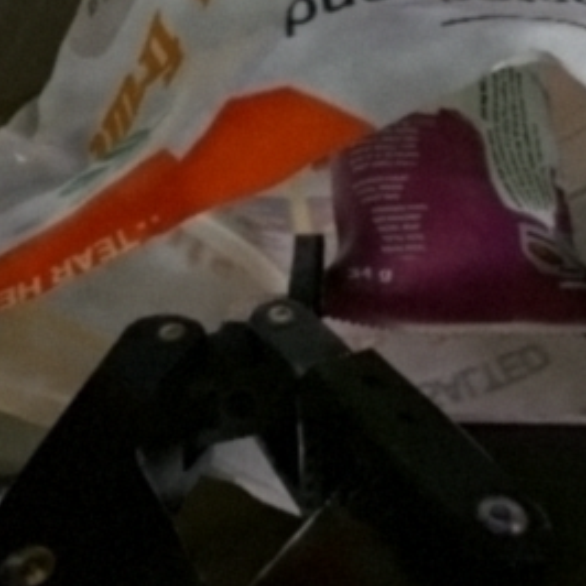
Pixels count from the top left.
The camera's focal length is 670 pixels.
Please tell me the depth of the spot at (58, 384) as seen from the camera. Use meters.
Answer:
Its depth is about 0.147 meters.
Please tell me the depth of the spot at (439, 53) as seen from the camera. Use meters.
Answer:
Its depth is about 0.081 meters.
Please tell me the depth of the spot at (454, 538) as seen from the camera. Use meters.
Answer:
Its depth is about 0.070 meters.
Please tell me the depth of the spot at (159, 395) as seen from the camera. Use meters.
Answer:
Its depth is about 0.103 meters.
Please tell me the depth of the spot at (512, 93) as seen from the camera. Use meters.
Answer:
Its depth is about 0.186 meters.
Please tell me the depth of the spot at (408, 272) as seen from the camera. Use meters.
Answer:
Its depth is about 0.150 meters.
